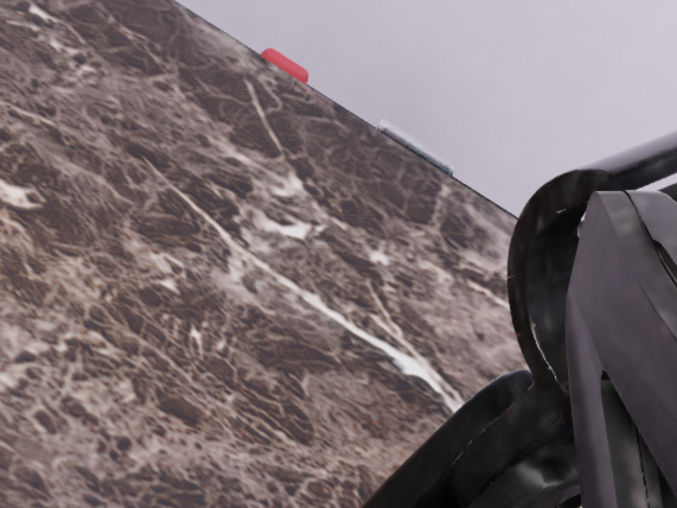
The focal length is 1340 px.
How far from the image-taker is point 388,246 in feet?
1.689

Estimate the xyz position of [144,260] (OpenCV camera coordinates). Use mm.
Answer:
(-64, 2, 436)

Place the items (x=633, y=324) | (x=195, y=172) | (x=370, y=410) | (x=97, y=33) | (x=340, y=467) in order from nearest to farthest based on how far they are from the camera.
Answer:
(x=633, y=324) → (x=340, y=467) → (x=370, y=410) → (x=195, y=172) → (x=97, y=33)

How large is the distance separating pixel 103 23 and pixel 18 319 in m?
0.177

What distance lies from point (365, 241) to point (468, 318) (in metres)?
0.048

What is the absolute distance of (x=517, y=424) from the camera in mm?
181

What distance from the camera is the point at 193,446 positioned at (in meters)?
0.388

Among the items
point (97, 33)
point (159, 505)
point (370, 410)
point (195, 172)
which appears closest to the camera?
point (159, 505)

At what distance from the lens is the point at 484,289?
0.527 m

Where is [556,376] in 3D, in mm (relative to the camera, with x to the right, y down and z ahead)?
(28, 16, 177)

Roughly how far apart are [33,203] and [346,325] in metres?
0.116

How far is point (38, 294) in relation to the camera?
15.73 inches

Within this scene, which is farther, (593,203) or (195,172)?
(195,172)

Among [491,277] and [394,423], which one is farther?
[491,277]

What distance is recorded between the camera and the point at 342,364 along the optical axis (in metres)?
0.449

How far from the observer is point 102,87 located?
19.46 inches

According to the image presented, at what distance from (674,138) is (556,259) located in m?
0.023

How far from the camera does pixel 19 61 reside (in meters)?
0.479

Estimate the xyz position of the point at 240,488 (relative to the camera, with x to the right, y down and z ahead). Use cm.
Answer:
(-2.8, 6.7, 38.6)

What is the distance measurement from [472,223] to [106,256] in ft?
0.607

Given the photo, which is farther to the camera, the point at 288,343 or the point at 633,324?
the point at 288,343

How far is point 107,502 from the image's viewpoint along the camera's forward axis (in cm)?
35.7

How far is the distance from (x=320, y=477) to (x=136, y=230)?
0.105 meters
